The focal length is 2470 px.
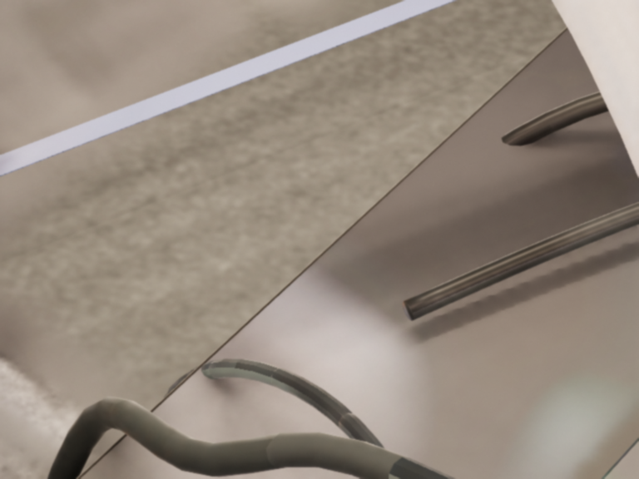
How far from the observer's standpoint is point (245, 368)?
642 mm

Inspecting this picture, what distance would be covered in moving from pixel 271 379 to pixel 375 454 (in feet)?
0.29

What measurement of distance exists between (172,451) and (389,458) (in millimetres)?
71

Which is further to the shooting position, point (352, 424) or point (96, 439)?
point (96, 439)

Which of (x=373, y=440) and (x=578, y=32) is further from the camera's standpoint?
(x=373, y=440)

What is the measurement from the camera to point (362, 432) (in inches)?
23.33

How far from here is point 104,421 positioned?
636mm

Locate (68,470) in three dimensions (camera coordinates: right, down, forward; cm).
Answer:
(-6.8, 6.2, 66.6)

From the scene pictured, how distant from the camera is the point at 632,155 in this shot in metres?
0.24

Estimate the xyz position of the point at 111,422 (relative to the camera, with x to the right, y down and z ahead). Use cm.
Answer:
(-5.3, 4.7, 63.1)

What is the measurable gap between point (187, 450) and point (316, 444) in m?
0.04

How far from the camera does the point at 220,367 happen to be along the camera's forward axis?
654 millimetres

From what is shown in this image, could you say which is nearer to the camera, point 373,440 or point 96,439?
point 373,440

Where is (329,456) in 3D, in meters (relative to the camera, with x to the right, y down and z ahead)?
(0.002, 0.049, 0.556)

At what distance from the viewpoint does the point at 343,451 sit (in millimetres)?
553

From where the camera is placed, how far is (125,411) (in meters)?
0.62

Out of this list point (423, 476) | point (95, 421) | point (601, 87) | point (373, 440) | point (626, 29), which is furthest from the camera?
point (95, 421)

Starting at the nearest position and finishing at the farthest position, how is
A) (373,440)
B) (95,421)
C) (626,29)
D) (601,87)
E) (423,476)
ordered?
1. (626,29)
2. (601,87)
3. (423,476)
4. (373,440)
5. (95,421)

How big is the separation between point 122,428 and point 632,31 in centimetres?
41.2

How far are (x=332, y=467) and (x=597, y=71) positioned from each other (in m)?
0.32

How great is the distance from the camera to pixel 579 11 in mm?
235

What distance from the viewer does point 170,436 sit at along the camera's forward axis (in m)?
0.60
